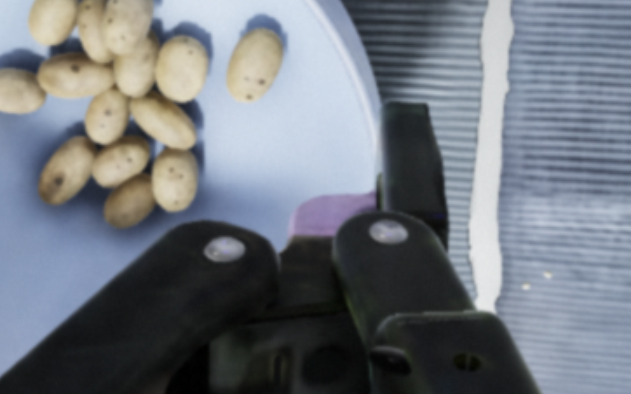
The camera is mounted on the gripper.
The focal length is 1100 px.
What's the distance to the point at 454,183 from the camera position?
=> 323mm
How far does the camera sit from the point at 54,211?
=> 334mm
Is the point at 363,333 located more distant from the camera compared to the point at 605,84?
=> no
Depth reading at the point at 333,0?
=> 243mm
